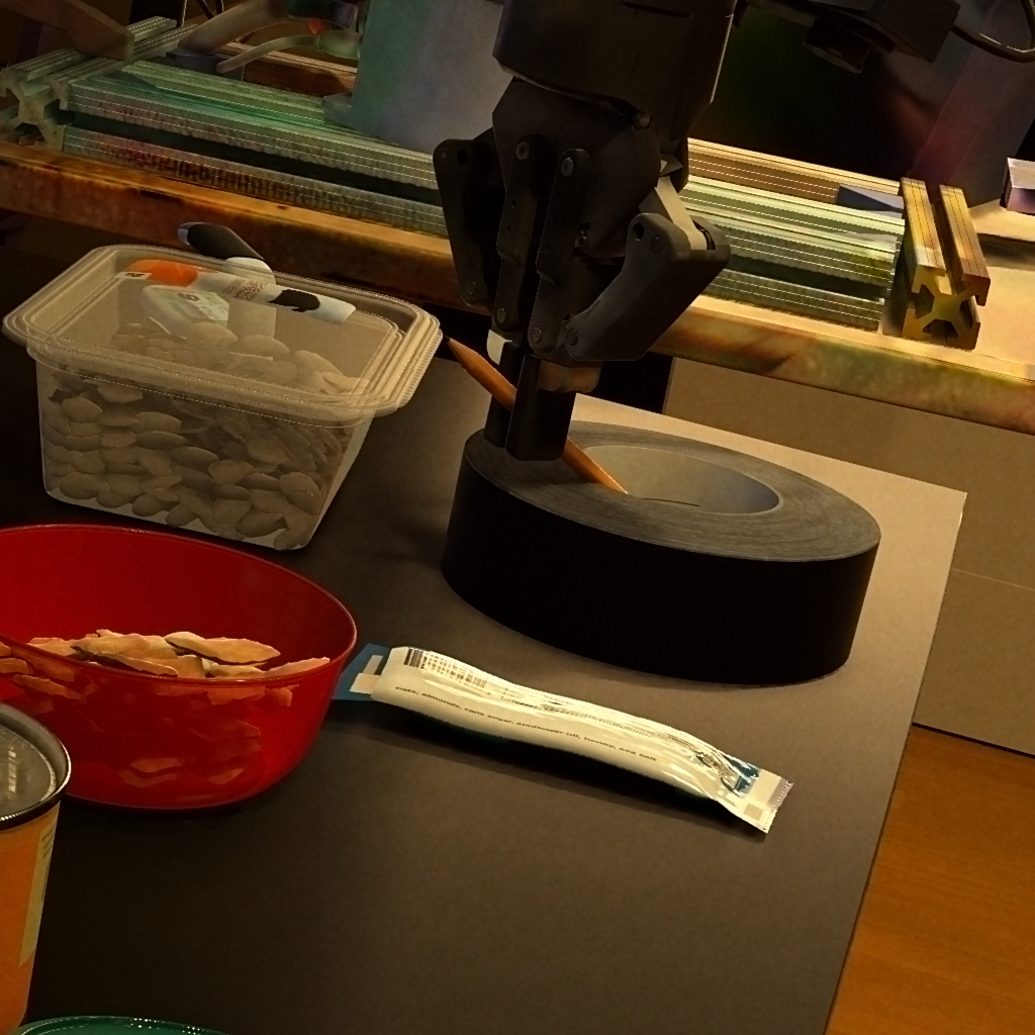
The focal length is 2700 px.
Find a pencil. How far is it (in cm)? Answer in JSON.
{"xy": [486, 373], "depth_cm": 91.1}
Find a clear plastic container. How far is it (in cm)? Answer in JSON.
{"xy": [215, 415], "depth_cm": 95.5}
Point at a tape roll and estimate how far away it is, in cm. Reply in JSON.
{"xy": [540, 545], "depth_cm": 93.4}
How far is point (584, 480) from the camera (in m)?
0.966
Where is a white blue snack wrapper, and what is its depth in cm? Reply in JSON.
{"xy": [437, 695], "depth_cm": 82.7}
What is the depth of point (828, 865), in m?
0.804
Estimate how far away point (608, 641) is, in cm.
93.0
